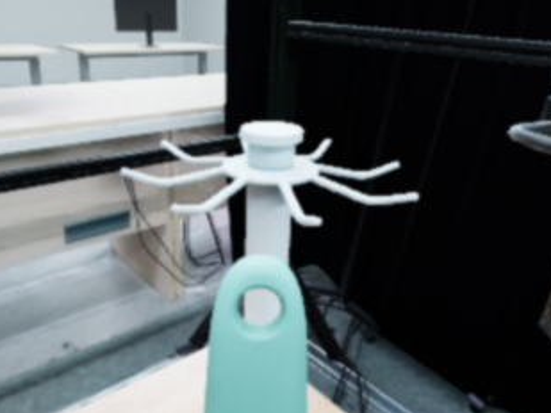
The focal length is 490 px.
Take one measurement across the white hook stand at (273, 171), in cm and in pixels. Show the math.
True size ≈ 5.6 cm
Endpoints: (246, 248), (291, 124)
Apparent size = √((291 − 246)² + (248 − 124)²) = 132 px
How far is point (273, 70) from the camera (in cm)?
142.5
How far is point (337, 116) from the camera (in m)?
1.80
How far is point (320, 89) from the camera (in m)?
1.73
